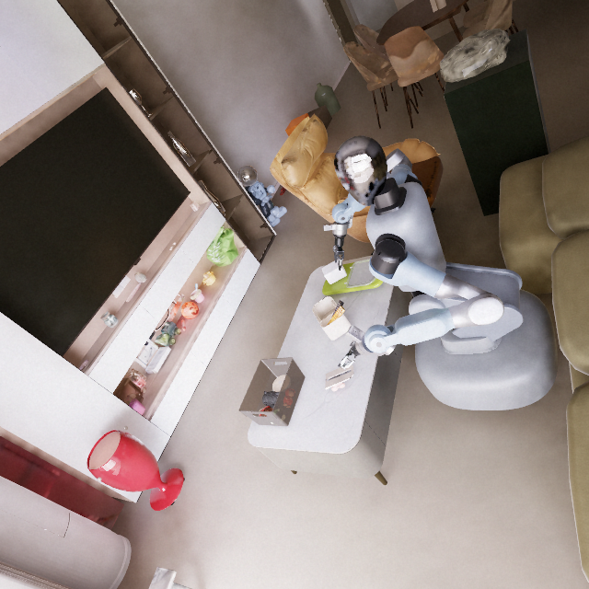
What depth does the camera see the spot at column 522, row 359 at? around 5.4ft
Checking: how far is the slotted plate at pixel column 337, row 385 from my camera right now? around 6.1ft
For the spot at column 541, row 360 and the beige divided storage box at pixel column 323, row 306, which is farther from the camera? the beige divided storage box at pixel column 323, row 306
So is the spot at column 527, row 307 further from the camera than 7.8ft, would you say? Yes or no? no
How far is the spot at column 341, row 320 to the beige divided storage box at pixel column 323, row 306? around 0.7ft
checking depth order, the spot at column 341, row 320 or the spot at column 491, row 385 nearer the camera? the spot at column 491, row 385
